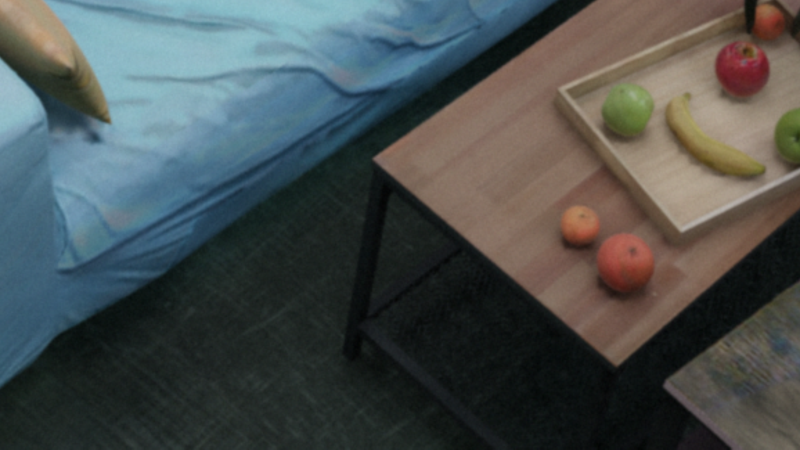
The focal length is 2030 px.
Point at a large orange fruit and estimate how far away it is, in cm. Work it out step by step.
Position in the image: (620, 255)
Endpoints: (604, 242), (646, 283)
Size in pixels = sqrt((646 - 604)^2 + (283 - 242)^2) = 59 px
Real size ≈ 7.7 cm
Depth = focal length * real size / size in pixels = 2030 * 7.7 / 59 = 264.9 cm
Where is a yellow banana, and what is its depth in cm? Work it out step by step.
Position in the image: (713, 148)
Endpoints: (668, 102), (743, 175)
Size in pixels = sqrt((743 - 668)^2 + (175 - 102)^2) = 105 px
Real size ≈ 15.2 cm
Depth = focal length * real size / size in pixels = 2030 * 15.2 / 105 = 293.9 cm
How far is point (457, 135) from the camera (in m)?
2.838
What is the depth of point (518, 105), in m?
2.888
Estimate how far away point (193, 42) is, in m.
2.894
